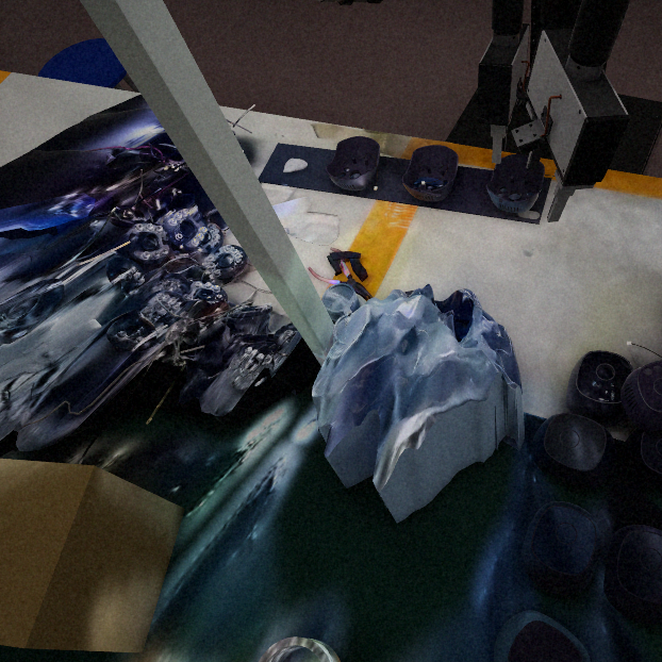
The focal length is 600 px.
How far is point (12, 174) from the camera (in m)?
1.01
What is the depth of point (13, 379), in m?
0.88
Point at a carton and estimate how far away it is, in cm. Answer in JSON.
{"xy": [112, 562], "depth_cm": 66.0}
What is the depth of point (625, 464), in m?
0.75
